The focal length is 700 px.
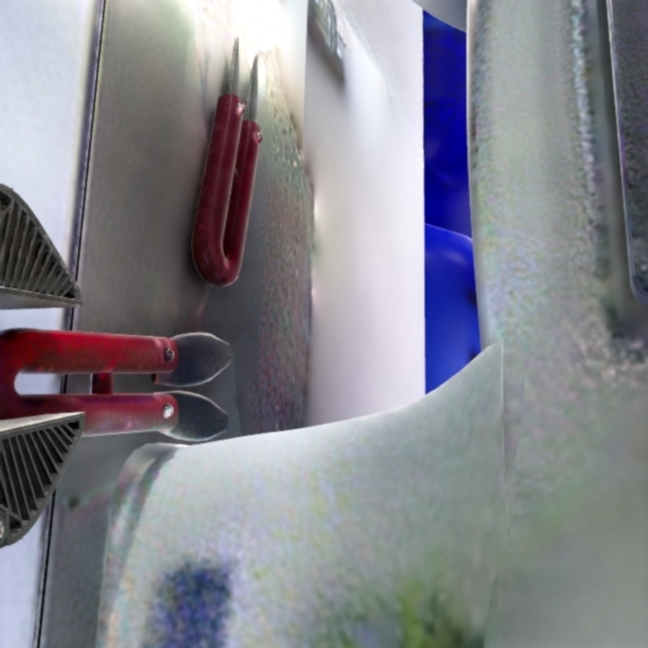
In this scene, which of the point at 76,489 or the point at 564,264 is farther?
the point at 76,489

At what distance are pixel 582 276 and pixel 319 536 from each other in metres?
0.11

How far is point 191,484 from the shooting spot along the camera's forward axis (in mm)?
234

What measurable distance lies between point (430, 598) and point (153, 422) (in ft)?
0.35

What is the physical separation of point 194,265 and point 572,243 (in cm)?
16.3

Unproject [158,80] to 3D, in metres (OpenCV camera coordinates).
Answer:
(-0.067, -0.099, 0.286)

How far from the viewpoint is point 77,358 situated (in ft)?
0.67

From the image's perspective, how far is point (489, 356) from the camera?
200 millimetres

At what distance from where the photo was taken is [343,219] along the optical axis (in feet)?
1.59

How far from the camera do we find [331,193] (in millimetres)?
466

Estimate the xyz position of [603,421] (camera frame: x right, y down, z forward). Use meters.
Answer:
(0.073, 0.026, 0.183)

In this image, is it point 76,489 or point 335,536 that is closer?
point 335,536

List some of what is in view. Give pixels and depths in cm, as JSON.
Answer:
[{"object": "red thread snips", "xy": [191, 366], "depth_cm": 26.9}]

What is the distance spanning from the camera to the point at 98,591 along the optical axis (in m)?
0.23

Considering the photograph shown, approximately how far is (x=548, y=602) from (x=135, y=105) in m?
0.22

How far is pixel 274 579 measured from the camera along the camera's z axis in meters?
0.21

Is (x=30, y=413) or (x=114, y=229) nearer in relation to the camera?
(x=30, y=413)

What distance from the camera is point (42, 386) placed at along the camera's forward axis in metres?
0.22
